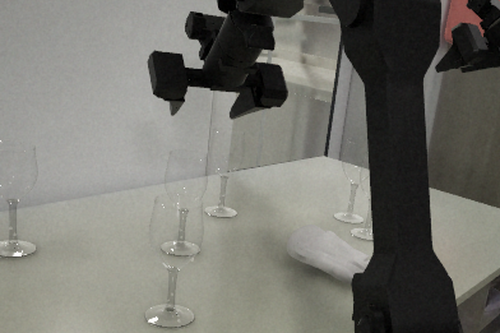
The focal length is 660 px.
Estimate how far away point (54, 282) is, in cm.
77.6
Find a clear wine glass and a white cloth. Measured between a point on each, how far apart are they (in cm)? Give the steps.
Clear wine glass: pixel (189, 170), depth ~ 86.2 cm
White cloth: pixel (336, 251), depth ~ 92.3 cm
Gap in the image plane ~ 22.2 cm
Depth gap = 92.3 - 86.2 = 6.1 cm
Distance = sqrt(gap in the image plane**2 + depth gap**2) = sqrt(22.2**2 + 6.1**2) = 23.0 cm
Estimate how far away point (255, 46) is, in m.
0.77
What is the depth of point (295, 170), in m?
1.45
